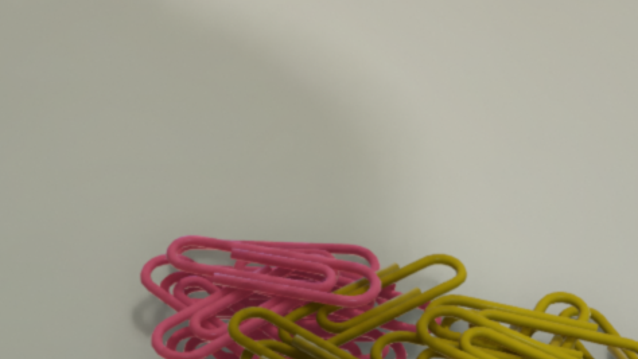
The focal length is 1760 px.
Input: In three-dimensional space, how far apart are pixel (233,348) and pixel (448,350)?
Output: 28 millimetres
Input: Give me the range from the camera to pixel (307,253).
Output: 247 millimetres
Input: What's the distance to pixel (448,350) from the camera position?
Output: 219 millimetres
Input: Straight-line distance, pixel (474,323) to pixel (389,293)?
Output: 16 millimetres
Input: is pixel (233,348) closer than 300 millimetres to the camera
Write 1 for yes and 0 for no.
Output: 1
